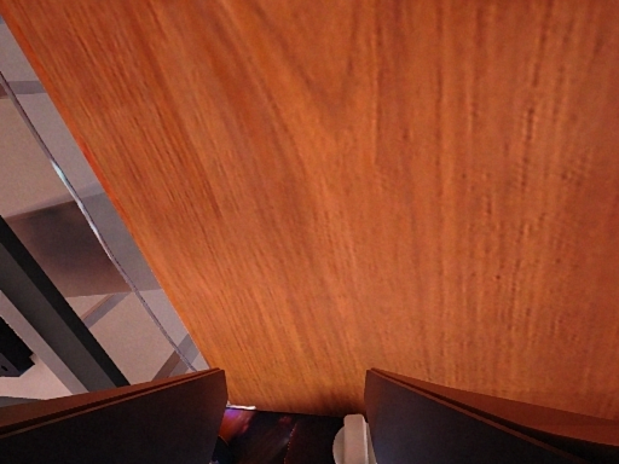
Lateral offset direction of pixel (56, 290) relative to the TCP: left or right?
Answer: left
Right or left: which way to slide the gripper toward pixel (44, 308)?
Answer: left
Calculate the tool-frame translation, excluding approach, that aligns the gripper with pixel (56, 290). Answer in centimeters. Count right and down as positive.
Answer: -18.0, 5.0
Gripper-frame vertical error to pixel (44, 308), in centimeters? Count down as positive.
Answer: 6.2
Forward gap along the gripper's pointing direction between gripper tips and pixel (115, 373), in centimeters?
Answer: 12.3
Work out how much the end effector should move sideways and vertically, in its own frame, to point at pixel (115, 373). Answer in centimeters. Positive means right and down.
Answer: -15.8, 13.3
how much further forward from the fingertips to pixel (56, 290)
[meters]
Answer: 0.123
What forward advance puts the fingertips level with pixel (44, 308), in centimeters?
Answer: 11.7
